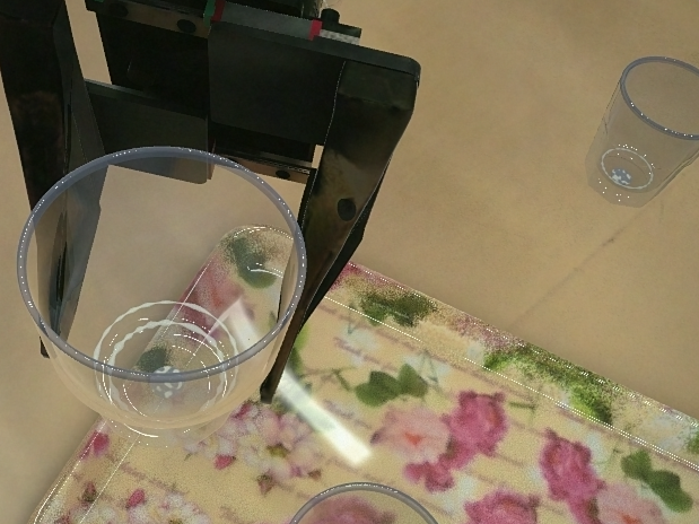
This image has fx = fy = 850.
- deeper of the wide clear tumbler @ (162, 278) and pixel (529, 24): pixel (529, 24)
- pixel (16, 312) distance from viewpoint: 409 mm
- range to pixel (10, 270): 422 mm
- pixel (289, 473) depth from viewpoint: 382 mm
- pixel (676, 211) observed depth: 529 mm
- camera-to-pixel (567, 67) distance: 591 mm
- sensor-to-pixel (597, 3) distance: 640 mm
